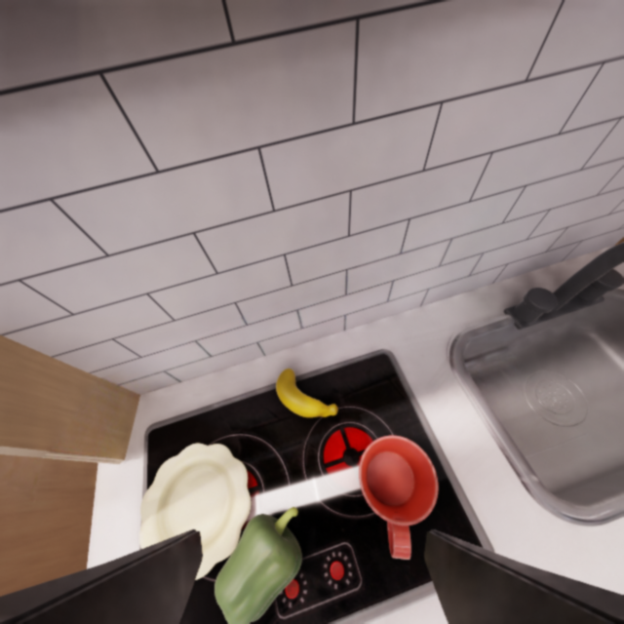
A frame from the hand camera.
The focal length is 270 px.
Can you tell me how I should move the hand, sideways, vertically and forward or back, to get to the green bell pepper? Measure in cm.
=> 4.3 cm left / 12.1 cm down / 7.0 cm forward.
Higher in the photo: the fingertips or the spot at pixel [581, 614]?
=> The fingertips.
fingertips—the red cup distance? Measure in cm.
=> 18.2 cm.
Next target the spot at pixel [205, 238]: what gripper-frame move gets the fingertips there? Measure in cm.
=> 6.6 cm left / 10.1 cm up / 10.2 cm forward.
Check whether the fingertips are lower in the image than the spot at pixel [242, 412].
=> Yes.
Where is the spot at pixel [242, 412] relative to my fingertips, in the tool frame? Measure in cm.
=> 7.2 cm left / 7.0 cm down / 18.2 cm forward.
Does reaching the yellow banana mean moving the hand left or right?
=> Left.
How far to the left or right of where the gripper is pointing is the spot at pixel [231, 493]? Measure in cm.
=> 7.2 cm left.
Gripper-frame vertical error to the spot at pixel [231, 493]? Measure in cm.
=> 11.7 cm down.
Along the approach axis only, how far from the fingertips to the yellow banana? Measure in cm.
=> 16.8 cm.
